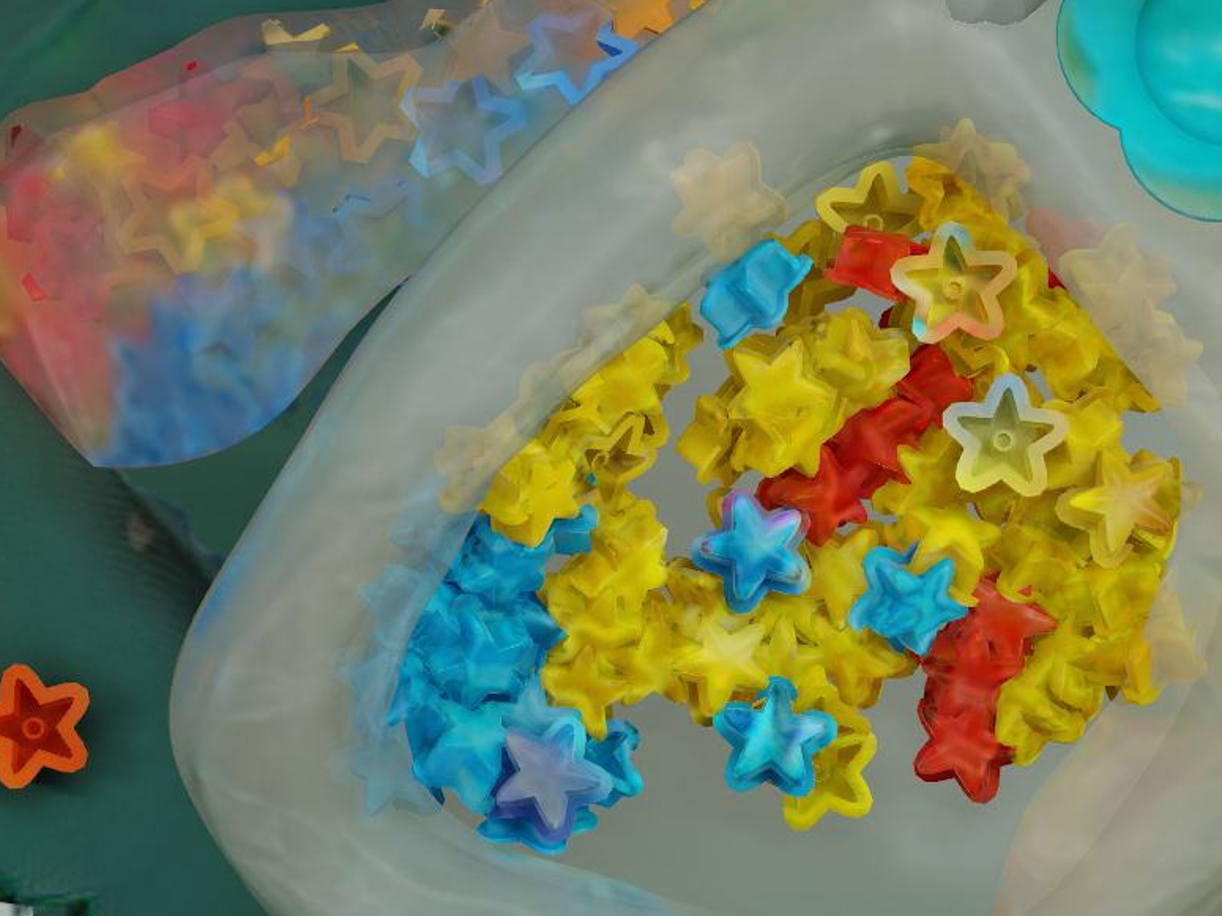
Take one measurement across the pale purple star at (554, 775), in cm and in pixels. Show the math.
True size ≈ 2.6 cm
Endpoints: (541, 835), (568, 717)
Size in the image = √((568 - 541)² + (835 - 717)²) = 121 px
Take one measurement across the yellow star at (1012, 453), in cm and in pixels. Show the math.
True size ≈ 2.6 cm
Endpoints: (995, 379), (1023, 496)
Size in the image = √((1023 - 995)² + (496 - 379)²) = 120 px
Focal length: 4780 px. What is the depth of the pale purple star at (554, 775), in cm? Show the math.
Distance from the camera = focal length × true size / size in the image = 4780 × 2.6 / 121 = 102.7 cm
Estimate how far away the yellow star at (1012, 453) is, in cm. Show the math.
Distance from the camera = focal length × true size / size in the image = 4780 × 2.6 / 120 = 103.6 cm
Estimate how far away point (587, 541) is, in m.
1.042
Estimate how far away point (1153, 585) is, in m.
1.042
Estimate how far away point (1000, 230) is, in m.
1.048
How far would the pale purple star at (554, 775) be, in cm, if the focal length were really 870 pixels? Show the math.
Distance from the camera = focal length × true size / size in the image = 870 × 2.6 / 121 = 18.7 cm
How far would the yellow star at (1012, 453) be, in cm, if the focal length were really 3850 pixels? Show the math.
Distance from the camera = focal length × true size / size in the image = 3850 × 2.6 / 120 = 83.4 cm
